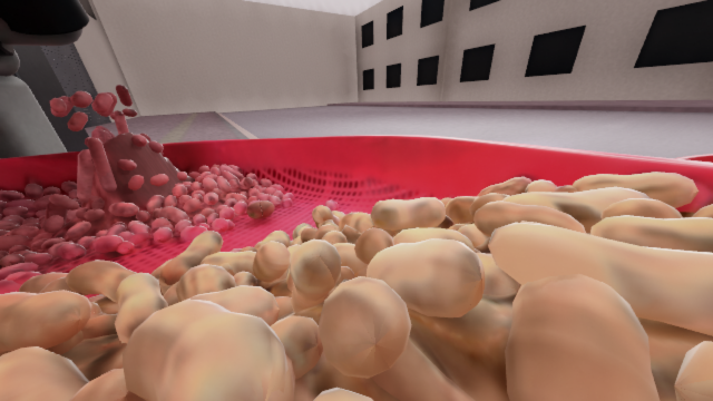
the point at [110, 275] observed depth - 7.4 centimeters
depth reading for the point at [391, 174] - 19.1 centimeters
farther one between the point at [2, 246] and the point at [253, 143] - the point at [253, 143]
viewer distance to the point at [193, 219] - 17.2 centimeters
